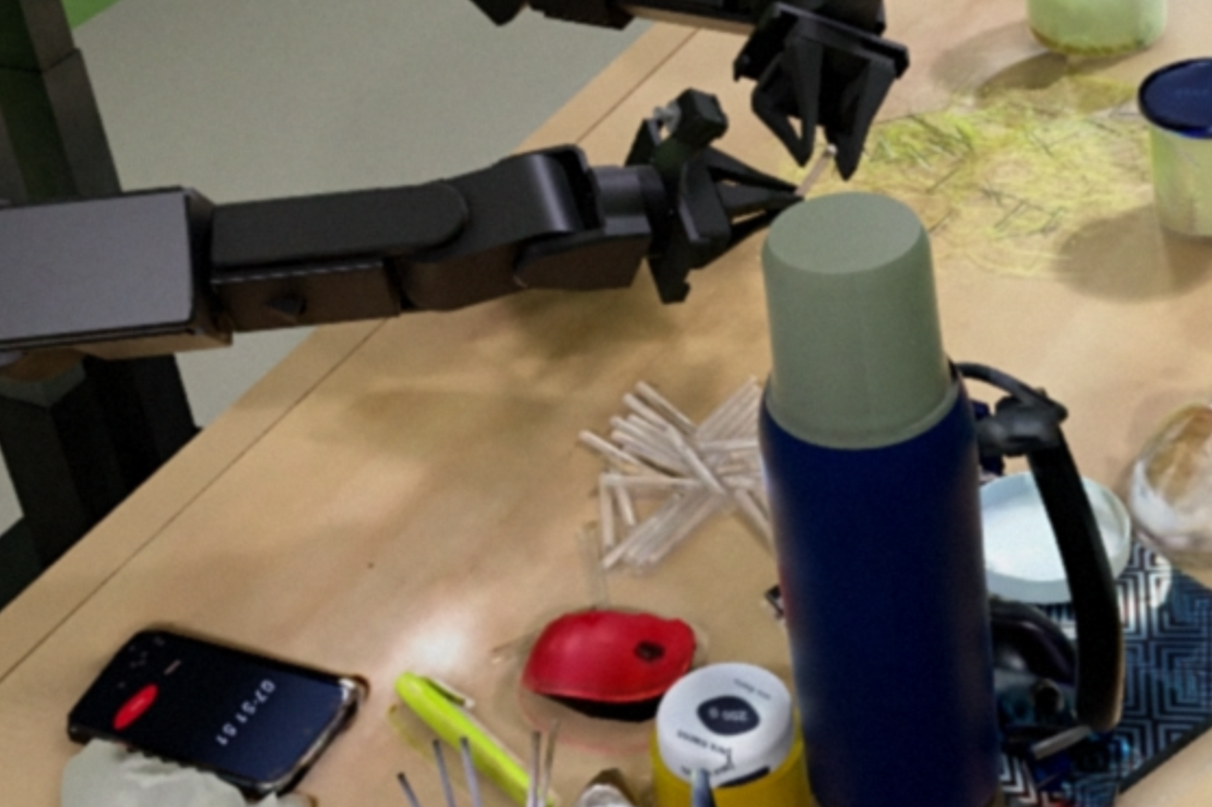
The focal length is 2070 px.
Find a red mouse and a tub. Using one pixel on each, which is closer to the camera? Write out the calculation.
Red mouse: at (625, 657), depth ≈ 112.3 cm
Tub: at (1180, 168), depth ≈ 143.6 cm
Depths: 112.3 < 143.6
Closer to the camera: red mouse
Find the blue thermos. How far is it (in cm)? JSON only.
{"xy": [884, 590], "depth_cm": 90.2}
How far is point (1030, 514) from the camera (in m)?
1.211
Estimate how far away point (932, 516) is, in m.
0.888
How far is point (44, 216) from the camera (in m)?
1.180
